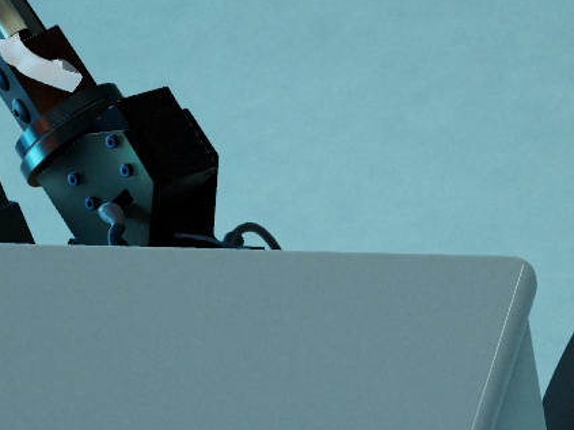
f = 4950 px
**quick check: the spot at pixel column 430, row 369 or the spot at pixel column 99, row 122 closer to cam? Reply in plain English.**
Pretty sure it's the spot at pixel column 430, row 369.

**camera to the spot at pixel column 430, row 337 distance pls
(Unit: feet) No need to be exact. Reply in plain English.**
I'd estimate 4 feet.

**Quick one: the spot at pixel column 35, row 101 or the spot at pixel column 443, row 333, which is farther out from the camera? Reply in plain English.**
It's the spot at pixel column 35, row 101.

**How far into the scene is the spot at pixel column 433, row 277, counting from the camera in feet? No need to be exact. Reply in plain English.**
It's about 5 feet away.

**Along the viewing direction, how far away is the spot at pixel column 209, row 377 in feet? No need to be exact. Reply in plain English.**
The spot at pixel column 209, row 377 sits about 4 feet away.

